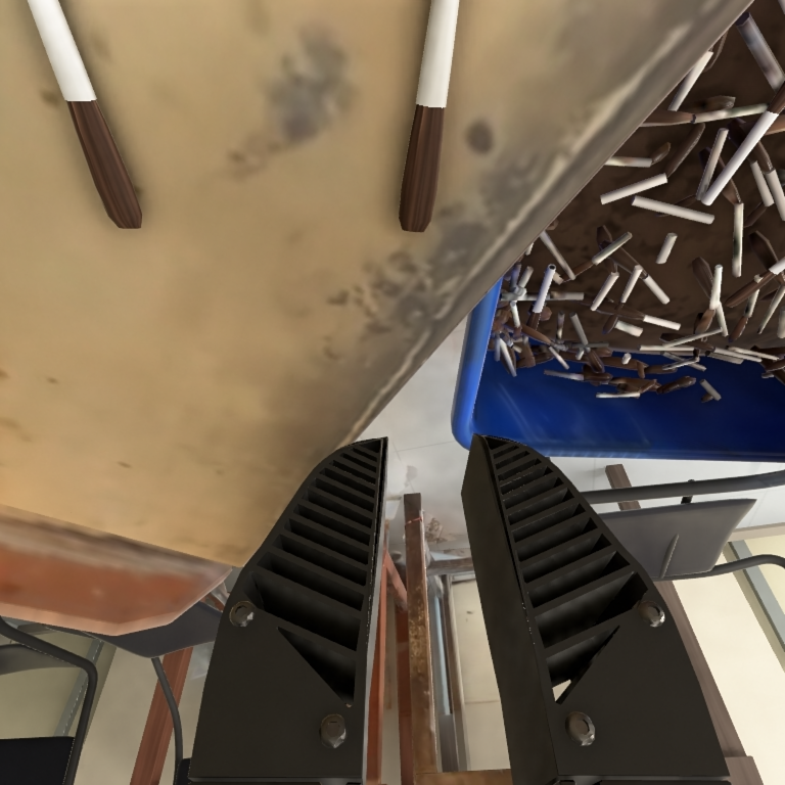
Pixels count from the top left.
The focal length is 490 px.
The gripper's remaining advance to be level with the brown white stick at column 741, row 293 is 15.1 centimetres.
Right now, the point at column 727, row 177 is 20.7 centimetres from the gripper tips.
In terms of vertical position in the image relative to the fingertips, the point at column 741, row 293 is further up.
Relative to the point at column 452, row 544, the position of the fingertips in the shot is higher.
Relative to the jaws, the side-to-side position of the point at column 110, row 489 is 11.5 centimetres left.
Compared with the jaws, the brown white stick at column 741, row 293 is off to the right.
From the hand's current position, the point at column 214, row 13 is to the left.
